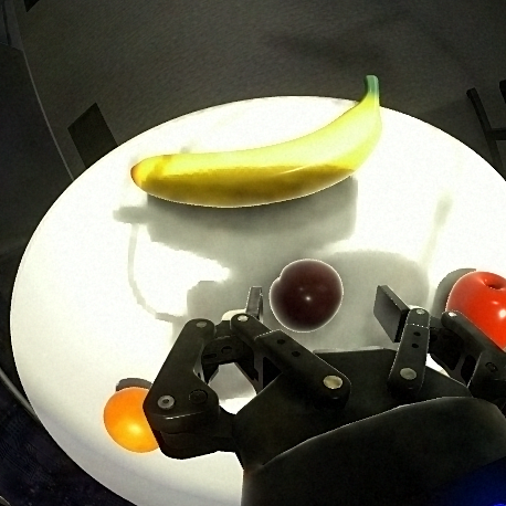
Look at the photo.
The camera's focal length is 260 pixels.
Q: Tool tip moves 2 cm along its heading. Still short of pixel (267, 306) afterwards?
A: yep
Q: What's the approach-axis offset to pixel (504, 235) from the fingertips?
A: 37 mm or so.
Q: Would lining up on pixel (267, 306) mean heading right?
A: nope
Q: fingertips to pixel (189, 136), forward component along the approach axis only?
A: About 30 mm along the axis.
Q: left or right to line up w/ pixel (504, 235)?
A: Right, as far as I can tell.
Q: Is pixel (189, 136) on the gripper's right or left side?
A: The answer is left.
